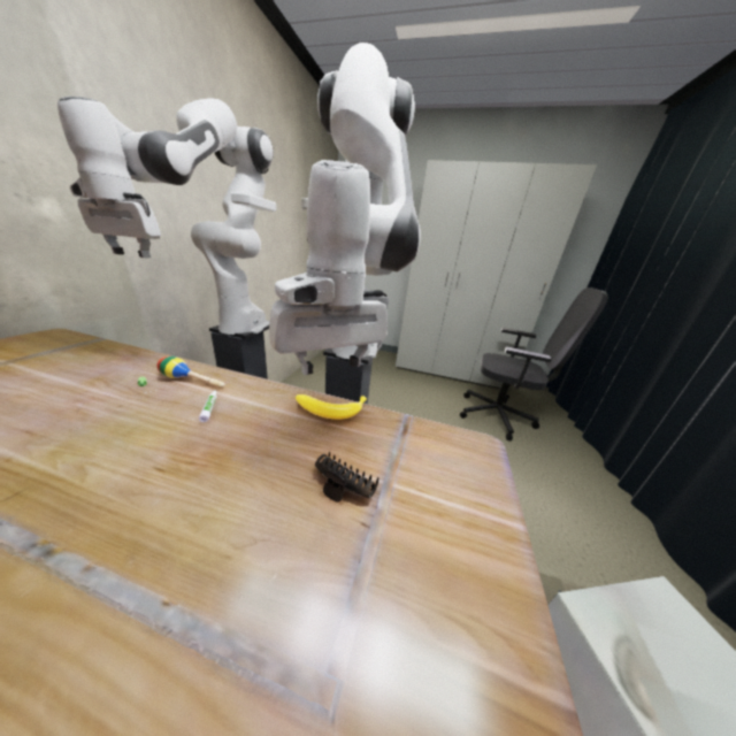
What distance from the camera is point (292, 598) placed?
28.7 centimetres

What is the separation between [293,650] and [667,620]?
1213mm

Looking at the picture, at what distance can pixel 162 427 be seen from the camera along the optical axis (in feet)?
1.679

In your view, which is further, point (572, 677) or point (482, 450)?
point (572, 677)

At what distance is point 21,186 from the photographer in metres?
0.786

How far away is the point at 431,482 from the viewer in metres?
0.452

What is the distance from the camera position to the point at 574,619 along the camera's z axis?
0.752 metres

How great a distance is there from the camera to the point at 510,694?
239 mm

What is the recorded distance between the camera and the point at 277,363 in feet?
7.501

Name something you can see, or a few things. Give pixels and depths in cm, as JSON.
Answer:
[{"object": "yellow banana", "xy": [353, 408], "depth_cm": 58.4}, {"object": "colourful maraca", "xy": [175, 366], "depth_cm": 65.4}]

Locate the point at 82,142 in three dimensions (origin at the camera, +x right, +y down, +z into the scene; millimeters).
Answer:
(-585, -463, 519)

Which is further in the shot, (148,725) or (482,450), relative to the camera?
(482,450)

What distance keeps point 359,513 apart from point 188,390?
0.530 m

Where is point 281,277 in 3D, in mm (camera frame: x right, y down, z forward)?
(-722, -751, 2111)

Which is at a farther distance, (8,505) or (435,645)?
(8,505)

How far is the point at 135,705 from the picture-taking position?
0.702 ft

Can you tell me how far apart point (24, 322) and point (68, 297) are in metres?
0.145

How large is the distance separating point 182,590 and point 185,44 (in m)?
2.002
